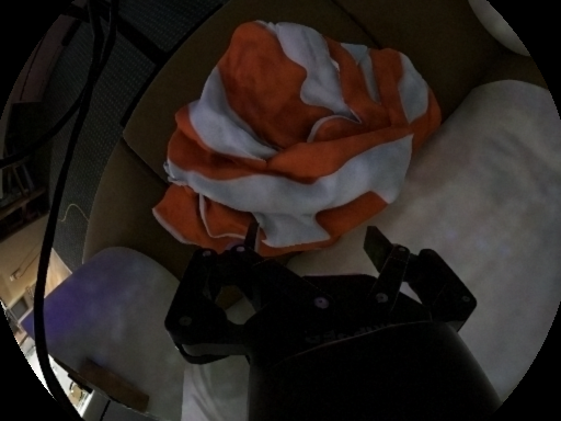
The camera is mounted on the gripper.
the spot at pixel column 139, row 265 left-right relation to gripper: Left
distance from camera to the spot at pixel column 347, row 131: 223 millimetres
fingertip-to-spot at pixel column 245, row 121 lateral offset: Left by 70 millimetres
the spot at pixel column 347, row 131 in-plane gripper correction: Right by 54 millimetres; up by 86 millimetres
tool tip to the spot at pixel column 245, row 121 along axis: 103 millimetres
depth at the spot at pixel column 139, row 265: 372 millimetres
